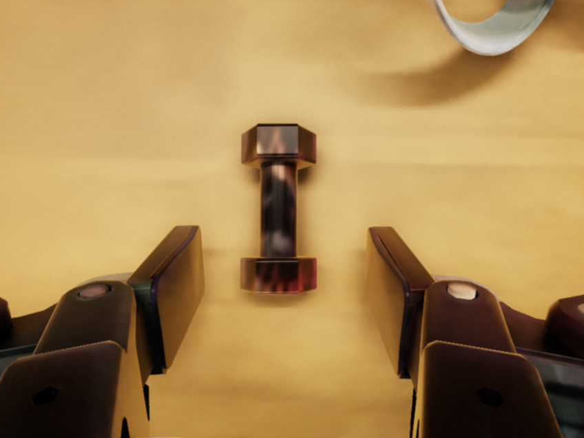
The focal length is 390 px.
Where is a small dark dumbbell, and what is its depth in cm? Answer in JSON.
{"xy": [277, 257], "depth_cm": 10.7}
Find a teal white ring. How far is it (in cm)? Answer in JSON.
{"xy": [515, 12], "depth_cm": 12.3}
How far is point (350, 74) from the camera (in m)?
0.129
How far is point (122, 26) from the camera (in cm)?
13.0
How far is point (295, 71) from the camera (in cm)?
13.0
